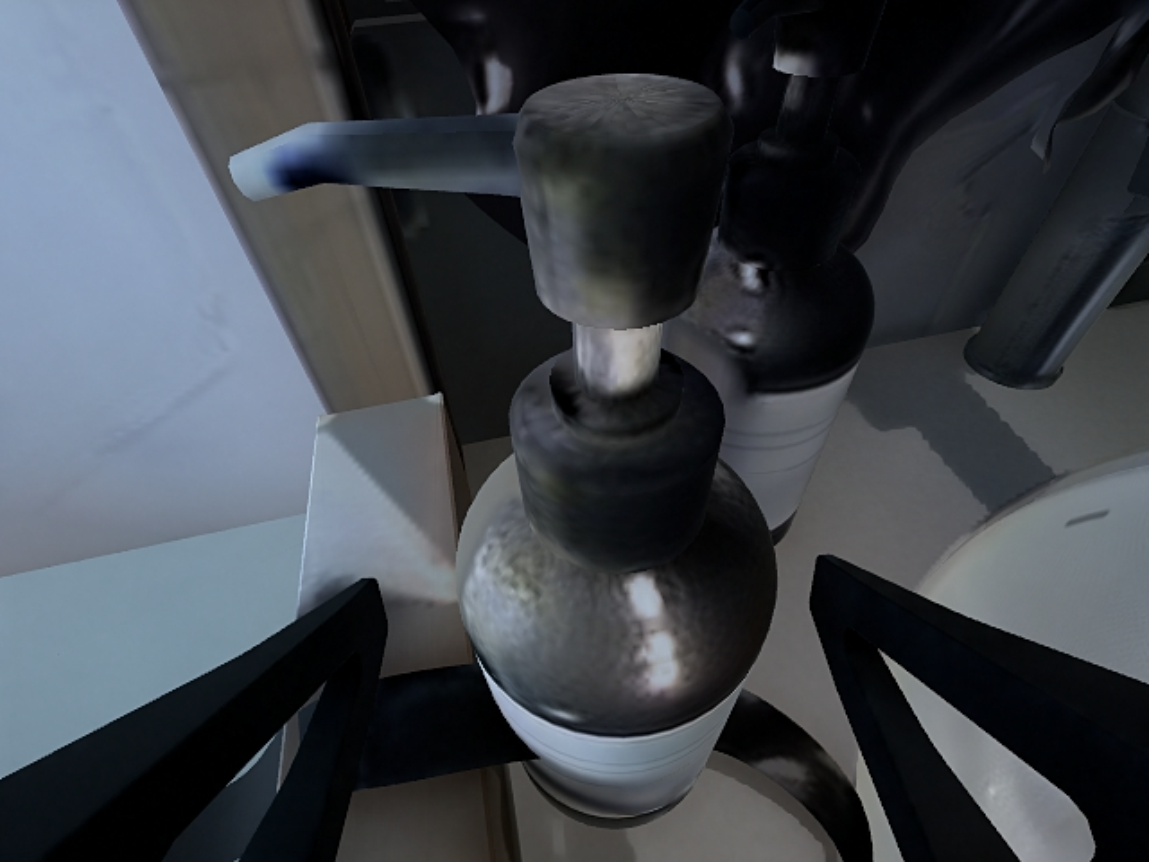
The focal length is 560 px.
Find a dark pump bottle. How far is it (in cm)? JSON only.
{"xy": [632, 717], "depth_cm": 8.6}
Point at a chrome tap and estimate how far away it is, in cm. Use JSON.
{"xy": [1085, 221], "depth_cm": 22.1}
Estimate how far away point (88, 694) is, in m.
0.284
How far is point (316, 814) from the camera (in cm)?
8.9
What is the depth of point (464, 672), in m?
0.124
